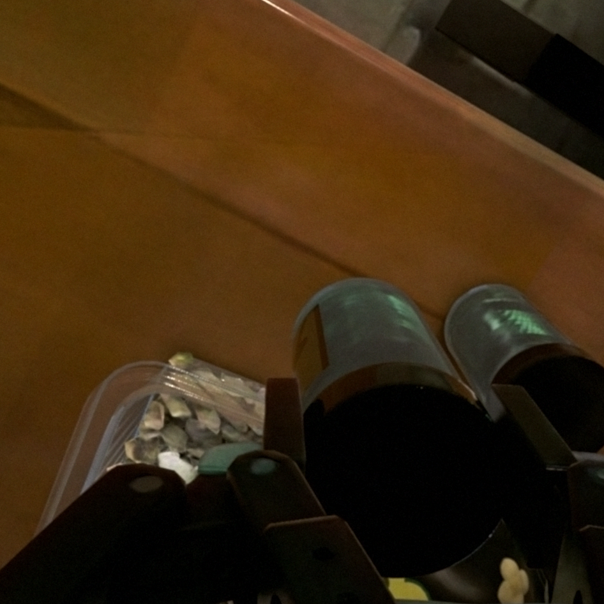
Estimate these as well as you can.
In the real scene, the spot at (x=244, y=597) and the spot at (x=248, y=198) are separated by 23.3 centimeters, point to point.
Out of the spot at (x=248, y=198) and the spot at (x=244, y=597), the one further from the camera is the spot at (x=248, y=198).
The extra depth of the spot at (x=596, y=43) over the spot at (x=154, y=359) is 83.1 centimeters.
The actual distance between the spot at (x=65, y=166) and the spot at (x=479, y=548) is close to 23.0 centimeters.
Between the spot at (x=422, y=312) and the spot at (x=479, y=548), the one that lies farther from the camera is the spot at (x=422, y=312).
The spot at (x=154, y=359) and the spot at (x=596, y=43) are 105.8 centimeters apart.
